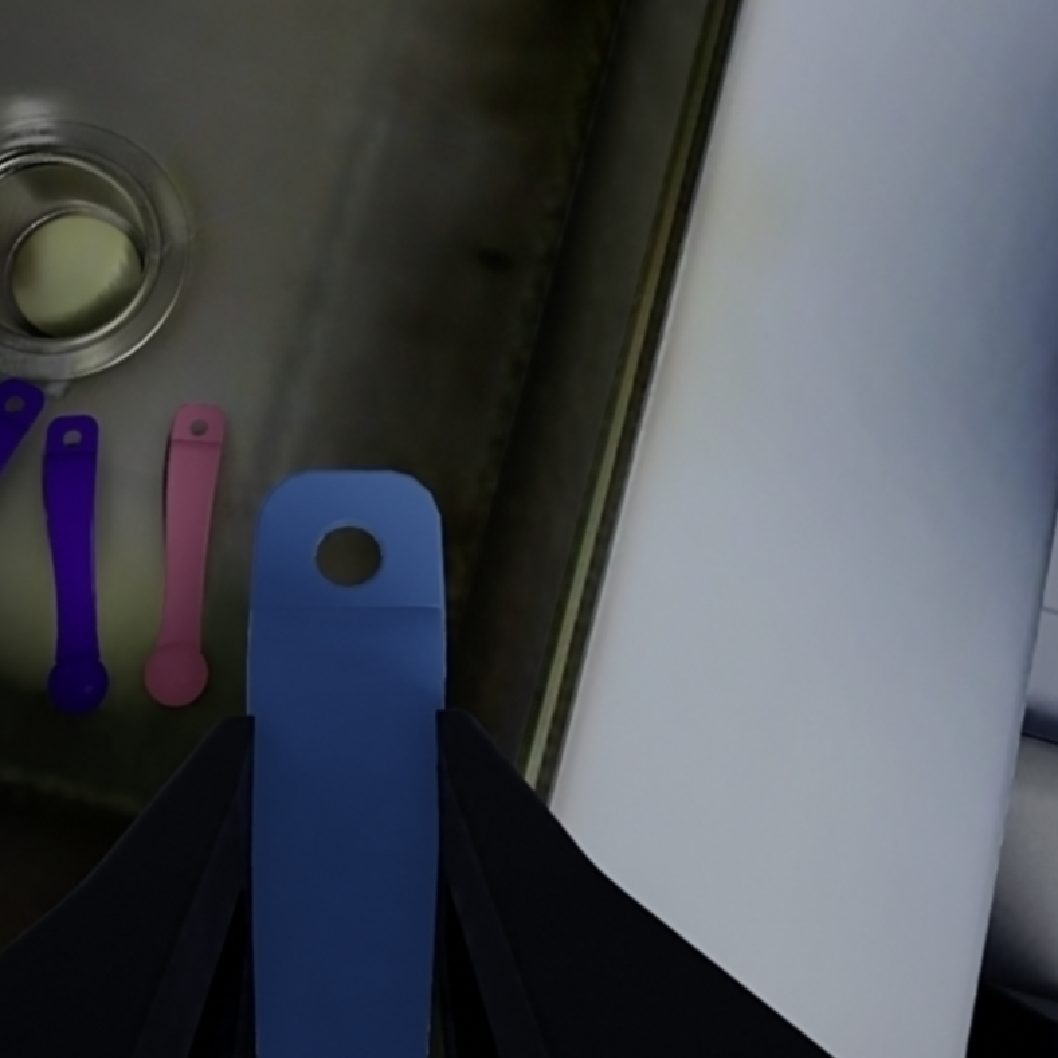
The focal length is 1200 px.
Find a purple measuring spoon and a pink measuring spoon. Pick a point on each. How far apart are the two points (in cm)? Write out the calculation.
Purple measuring spoon: pixel (70, 559), depth: about 42.3 cm
Pink measuring spoon: pixel (187, 496), depth: about 42.6 cm
Difference across the image: about 4.6 cm
Depth difference = 42.6 - 42.3 = 0.3 cm
Total distance = sqrt(difference across the image^2 + depth difference^2) = sqrt(4.6^2 + 0.3^2) = 4.6 cm
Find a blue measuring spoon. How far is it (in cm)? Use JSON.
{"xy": [324, 659], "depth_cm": 11.0}
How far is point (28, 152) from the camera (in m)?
0.454
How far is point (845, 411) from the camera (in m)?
0.233
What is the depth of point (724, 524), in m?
0.228
